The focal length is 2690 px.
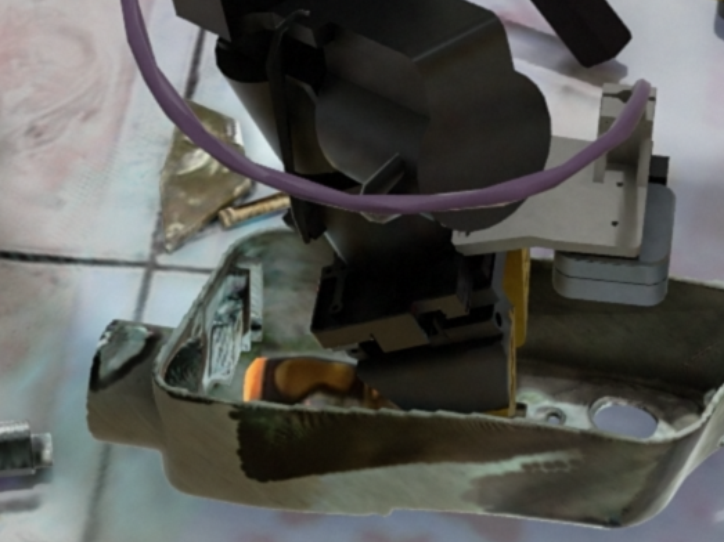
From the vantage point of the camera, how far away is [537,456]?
1.033 m

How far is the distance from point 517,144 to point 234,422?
20.1 centimetres

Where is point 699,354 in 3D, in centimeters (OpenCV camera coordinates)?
(13.8, 3.4, 110.4)

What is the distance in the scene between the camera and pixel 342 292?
99.7 centimetres

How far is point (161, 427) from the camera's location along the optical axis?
1.056 m

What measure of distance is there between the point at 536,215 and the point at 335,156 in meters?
0.094

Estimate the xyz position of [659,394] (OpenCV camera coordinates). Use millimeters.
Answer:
(123, 51, 1111)

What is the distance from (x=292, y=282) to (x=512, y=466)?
134 millimetres

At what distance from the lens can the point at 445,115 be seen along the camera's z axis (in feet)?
2.862

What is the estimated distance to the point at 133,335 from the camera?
1064 millimetres

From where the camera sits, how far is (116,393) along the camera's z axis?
1054 millimetres

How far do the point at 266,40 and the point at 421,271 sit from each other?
111 millimetres

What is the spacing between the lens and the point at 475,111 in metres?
0.880

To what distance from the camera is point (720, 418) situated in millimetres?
1056

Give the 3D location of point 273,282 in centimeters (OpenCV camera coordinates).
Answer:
(-3.7, 0.5, 111.4)

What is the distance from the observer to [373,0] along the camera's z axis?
0.901 meters
